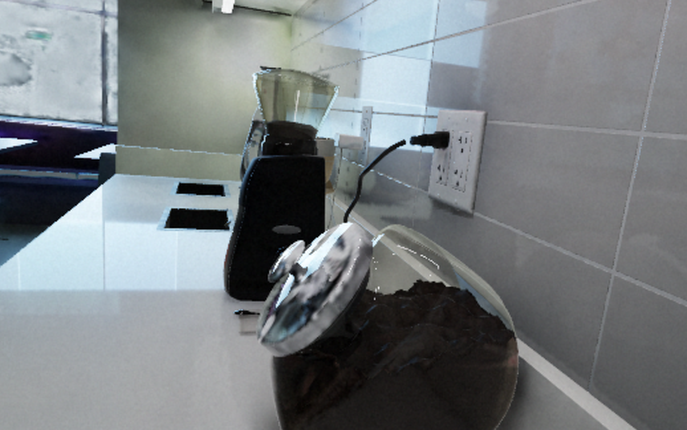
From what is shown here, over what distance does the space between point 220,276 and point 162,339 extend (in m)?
0.265

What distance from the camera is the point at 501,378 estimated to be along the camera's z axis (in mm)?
440

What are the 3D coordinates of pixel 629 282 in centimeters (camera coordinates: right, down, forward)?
(20.7, 4.8, 36.6)

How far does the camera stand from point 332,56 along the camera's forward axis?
4.433 ft

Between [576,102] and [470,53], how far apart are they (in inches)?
8.59

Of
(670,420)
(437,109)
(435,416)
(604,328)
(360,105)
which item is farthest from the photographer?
(360,105)

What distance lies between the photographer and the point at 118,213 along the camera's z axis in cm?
136.6

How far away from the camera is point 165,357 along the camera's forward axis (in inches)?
24.74

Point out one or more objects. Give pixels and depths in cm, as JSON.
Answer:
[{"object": "jar lid", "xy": [316, 280], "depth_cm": 42.6}]

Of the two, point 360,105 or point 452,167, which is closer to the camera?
point 452,167

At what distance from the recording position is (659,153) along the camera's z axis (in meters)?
0.347

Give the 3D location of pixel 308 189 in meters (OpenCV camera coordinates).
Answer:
(-0.052, -0.039, 0.806)

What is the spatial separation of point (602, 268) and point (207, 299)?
60.1 cm

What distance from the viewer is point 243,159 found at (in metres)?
1.907

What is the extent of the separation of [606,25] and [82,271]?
0.848 metres

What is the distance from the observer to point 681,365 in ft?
1.052

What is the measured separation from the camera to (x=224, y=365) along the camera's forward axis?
2.031 feet

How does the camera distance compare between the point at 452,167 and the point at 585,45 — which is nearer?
the point at 585,45
